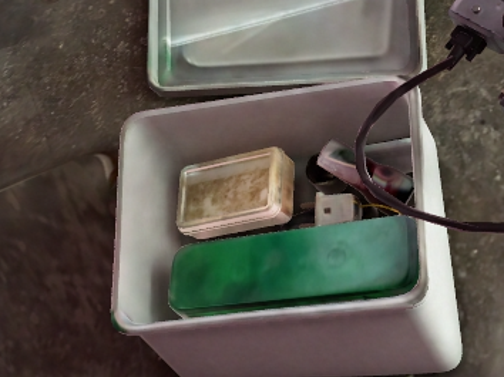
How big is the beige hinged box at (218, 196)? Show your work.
Physical size ~ 10.1 cm
Edge pixels: (178, 204), (293, 182)
Size in the image = sqrt((293 - 178)**2 + (204 - 182)**2) = 117 px
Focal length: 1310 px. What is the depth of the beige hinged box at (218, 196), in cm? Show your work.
Depth = focal length * physical size / size in the image = 1310 * 10.1 / 117 = 113.1 cm
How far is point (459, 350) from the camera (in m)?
0.98
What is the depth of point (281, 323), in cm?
97.0
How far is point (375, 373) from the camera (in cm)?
99.9
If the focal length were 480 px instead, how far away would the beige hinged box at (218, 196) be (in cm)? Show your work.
Depth = focal length * physical size / size in the image = 480 * 10.1 / 117 = 41.4 cm
